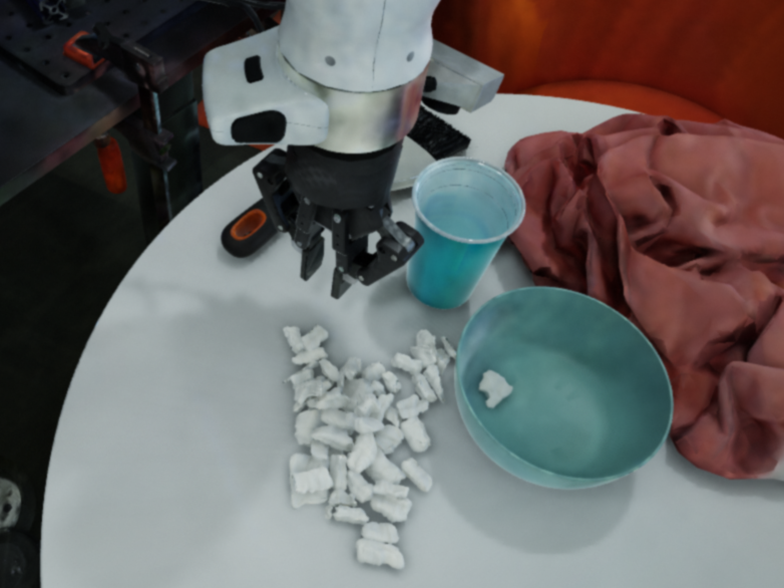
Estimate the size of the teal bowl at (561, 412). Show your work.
True size ≈ 17.5 cm
Edges: (455, 387), (671, 387)
Size in pixels = 671 − 455 = 216 px
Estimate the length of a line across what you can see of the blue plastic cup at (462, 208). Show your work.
True size ≈ 13.4 cm
Edges: (408, 287), (493, 164)
Size in pixels = √((493 − 408)² + (287 − 164)²) = 150 px
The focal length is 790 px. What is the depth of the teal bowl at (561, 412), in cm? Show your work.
Distance from the camera = focal length × true size ÷ size in pixels = 790 × 17.5 ÷ 216 = 64.0 cm
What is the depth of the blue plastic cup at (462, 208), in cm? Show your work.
Distance from the camera = focal length × true size ÷ size in pixels = 790 × 13.4 ÷ 150 = 70.6 cm
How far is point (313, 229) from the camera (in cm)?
58.4
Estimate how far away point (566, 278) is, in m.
0.721
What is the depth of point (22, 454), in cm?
138.9
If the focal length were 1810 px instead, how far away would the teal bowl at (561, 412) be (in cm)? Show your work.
Distance from the camera = focal length × true size ÷ size in pixels = 1810 × 17.5 ÷ 216 = 146.6 cm
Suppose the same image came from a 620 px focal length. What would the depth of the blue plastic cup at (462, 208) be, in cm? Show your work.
Distance from the camera = focal length × true size ÷ size in pixels = 620 × 13.4 ÷ 150 = 55.4 cm
